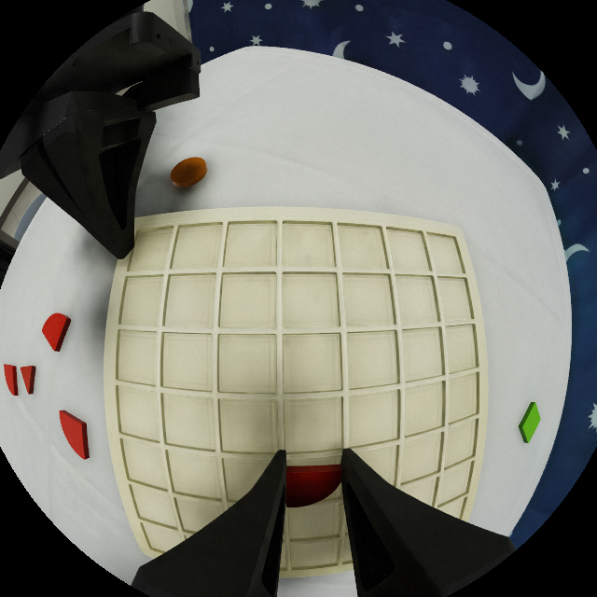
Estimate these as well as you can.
Tool tip moves 0.04 meters along its heading. Still short of the orange disc afterwards?
A. Yes
B. No

A. Yes

How far is the green tile at (525, 423) beyond where the jaws currently end, along the gripper axis, in metres?

0.008 meters

Give the horizontal offset in the image from the fingertips to the green tile at (525, 423).
A. right 0.166 meters
B. left 0.166 meters

A. right 0.166 meters

